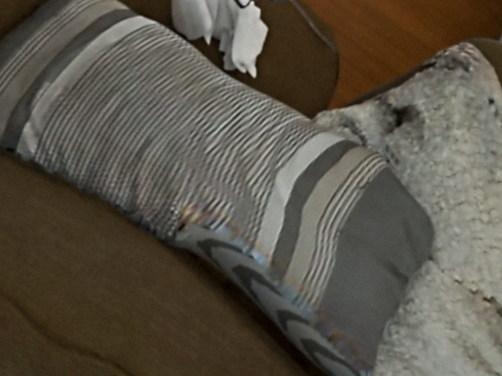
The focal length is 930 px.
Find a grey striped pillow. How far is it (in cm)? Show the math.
Pixel: (58, 71)
Edge pixels: (8, 34), (404, 296)
Apparent size = √((404 − 8)² + (296 − 34)²) = 475 px
True size ≈ 60.1 cm
Depth = focal length × true size / apparent size = 930 × 60.1 / 475 = 117.7 cm
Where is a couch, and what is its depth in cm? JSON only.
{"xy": [160, 356], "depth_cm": 84.6}
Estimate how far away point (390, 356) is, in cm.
107.9
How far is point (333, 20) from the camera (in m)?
2.148
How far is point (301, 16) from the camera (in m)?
1.465
